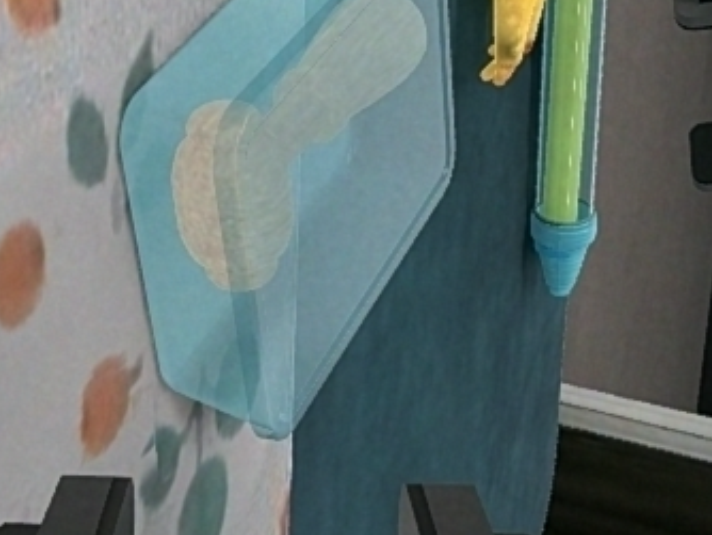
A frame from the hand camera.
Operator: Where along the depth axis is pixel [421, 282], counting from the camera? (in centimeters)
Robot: 64 cm
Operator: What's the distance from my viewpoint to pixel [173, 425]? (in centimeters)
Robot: 45 cm
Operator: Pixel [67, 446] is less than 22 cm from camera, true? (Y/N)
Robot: N
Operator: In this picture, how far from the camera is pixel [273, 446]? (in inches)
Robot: 21 in
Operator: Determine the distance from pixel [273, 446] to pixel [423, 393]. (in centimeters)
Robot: 16 cm
